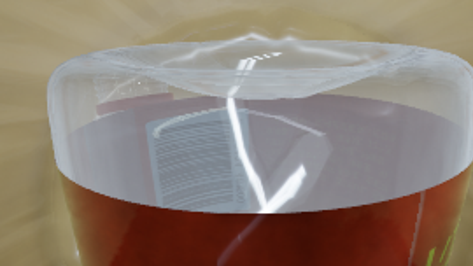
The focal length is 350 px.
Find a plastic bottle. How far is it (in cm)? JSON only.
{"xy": [258, 265], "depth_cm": 3.2}
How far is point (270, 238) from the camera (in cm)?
3.1
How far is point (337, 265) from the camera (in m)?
0.033
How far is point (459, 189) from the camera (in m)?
0.038
